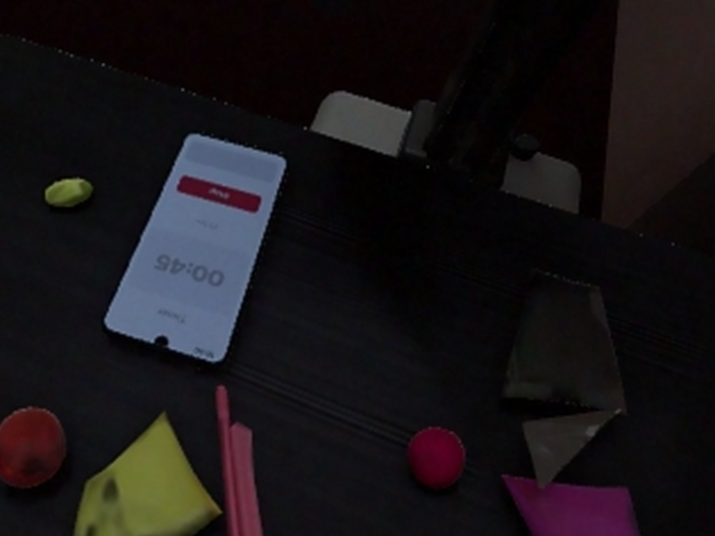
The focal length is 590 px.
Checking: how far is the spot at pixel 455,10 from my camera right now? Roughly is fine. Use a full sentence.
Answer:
From the viewpoint of this photo, the spot at pixel 455,10 is 159 centimetres away.
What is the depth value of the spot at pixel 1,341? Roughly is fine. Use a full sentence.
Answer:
In this image, the depth of the spot at pixel 1,341 is roughly 28 centimetres.
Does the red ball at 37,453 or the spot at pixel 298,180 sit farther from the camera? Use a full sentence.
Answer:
For the red ball at 37,453 versus the spot at pixel 298,180, the deeper object is the spot at pixel 298,180.
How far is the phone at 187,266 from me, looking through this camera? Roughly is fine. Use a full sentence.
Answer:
The phone at 187,266 lies at roughly 31 centimetres from the camera.
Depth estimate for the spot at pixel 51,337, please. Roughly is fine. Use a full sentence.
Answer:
The camera sees the spot at pixel 51,337 at a depth of 29 centimetres.
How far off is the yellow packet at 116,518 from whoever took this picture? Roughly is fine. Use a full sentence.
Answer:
Measured from the camera, the yellow packet at 116,518 is 24 centimetres away.
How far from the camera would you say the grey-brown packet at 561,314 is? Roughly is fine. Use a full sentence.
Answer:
The camera is separated from the grey-brown packet at 561,314 by 34 centimetres.
